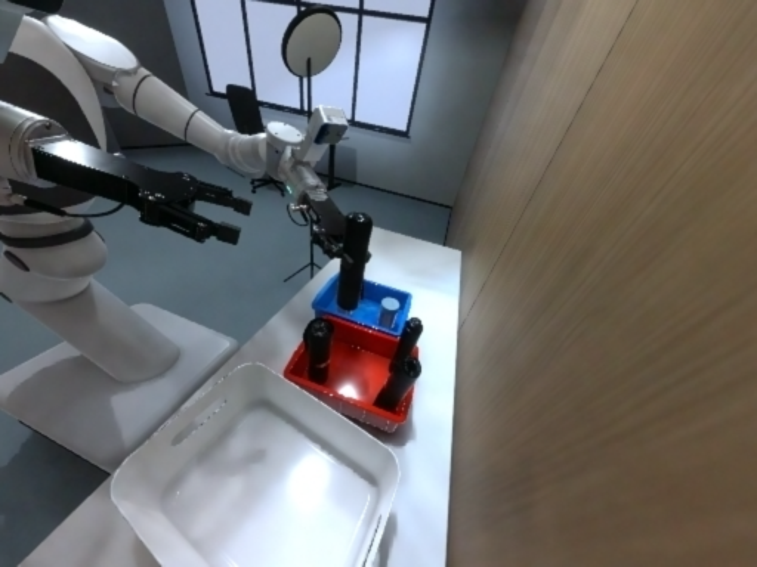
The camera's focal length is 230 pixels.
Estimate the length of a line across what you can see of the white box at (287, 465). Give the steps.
Physical span ≈ 34.3 cm
Edge pixels: (121, 465), (399, 465)
Span in pixels = 399 − 121 = 278 px
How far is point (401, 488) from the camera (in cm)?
38.8
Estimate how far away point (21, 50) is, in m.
0.369
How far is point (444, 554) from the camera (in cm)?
33.6
